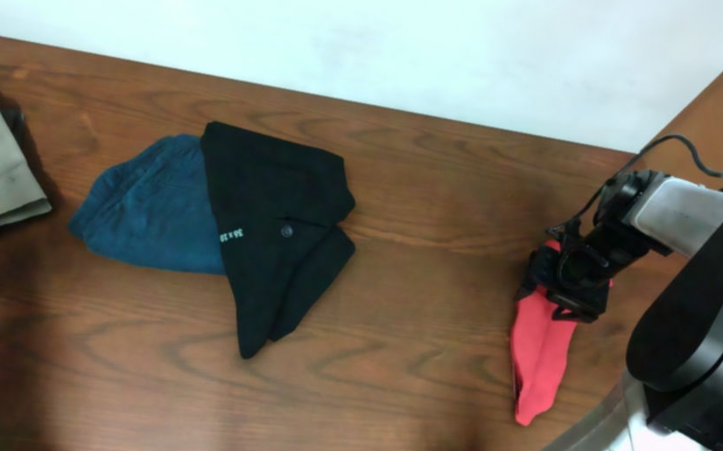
depth of the black cloth at pixel (277, 232)
[millimetres]
~540mm
How much more depth does the surface at (513, 216) have than the surface at (143, 344)? [millimetres]
~249mm
distance from camera to the surface at (480, 359)? [millimetres]
~602mm
is the camera less than 380mm away from the surface at (144, 245)
Write 1 for yes and 0 for no.
0
